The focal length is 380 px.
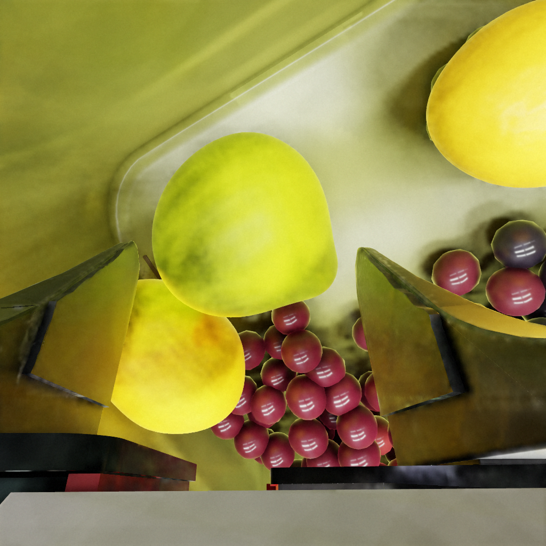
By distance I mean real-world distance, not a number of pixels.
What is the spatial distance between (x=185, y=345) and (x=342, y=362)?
8.8 centimetres

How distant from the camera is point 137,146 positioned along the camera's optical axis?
0.622ft

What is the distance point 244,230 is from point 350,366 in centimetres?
15.0

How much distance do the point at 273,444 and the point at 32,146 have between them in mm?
197

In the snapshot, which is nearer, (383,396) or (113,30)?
(113,30)

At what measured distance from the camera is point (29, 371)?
0.276 ft

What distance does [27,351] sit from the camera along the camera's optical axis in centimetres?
8.6

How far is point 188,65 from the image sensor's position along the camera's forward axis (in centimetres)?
12.0

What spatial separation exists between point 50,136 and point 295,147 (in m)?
0.105

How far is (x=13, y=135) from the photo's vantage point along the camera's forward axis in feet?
0.342

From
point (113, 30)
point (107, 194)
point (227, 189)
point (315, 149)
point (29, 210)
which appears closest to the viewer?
point (113, 30)

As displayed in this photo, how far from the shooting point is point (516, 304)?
15.8 centimetres

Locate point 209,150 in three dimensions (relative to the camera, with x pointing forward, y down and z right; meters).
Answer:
(0.125, -0.041, -0.021)

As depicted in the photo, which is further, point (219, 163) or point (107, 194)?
point (107, 194)

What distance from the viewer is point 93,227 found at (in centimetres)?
20.1

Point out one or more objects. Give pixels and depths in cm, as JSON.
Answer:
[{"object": "green fruit", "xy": [271, 207], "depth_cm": 11.6}]

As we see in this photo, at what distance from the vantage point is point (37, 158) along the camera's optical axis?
132 millimetres

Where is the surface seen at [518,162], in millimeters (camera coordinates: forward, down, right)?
(115, -33, 75)
